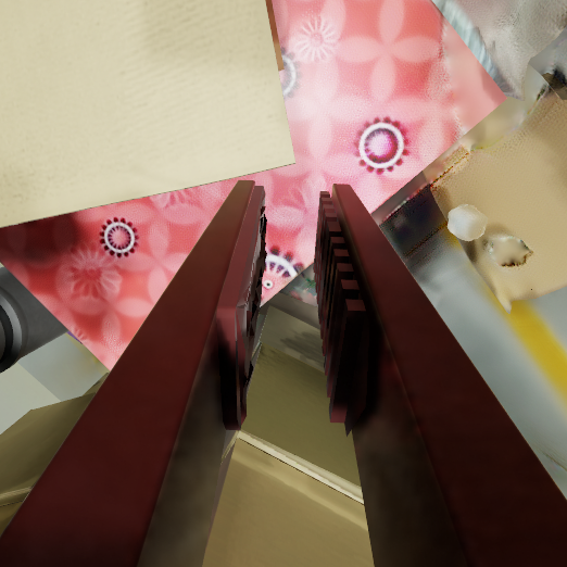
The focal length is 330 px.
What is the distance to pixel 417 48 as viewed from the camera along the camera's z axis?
0.336 meters

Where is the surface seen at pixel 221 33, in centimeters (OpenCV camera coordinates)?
(-2.6, -10.5, 12.3)

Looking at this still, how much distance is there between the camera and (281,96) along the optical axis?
0.128 m

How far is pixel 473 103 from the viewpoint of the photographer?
0.351 m

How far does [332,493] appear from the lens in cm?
52.0

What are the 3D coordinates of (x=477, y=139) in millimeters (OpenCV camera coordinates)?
(274, -208, 439)

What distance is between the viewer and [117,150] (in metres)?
0.138

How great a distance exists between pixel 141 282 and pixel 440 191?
44.4cm

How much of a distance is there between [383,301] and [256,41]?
5.33 inches

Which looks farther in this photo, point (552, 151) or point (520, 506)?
point (552, 151)

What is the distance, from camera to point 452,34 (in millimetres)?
330

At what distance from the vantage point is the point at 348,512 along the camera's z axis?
1.662ft

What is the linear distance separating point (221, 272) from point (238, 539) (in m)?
0.448

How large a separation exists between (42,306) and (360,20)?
2.063 feet

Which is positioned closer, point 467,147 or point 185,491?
point 185,491

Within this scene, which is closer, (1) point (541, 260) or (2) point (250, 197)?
(2) point (250, 197)

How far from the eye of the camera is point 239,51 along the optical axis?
125 mm
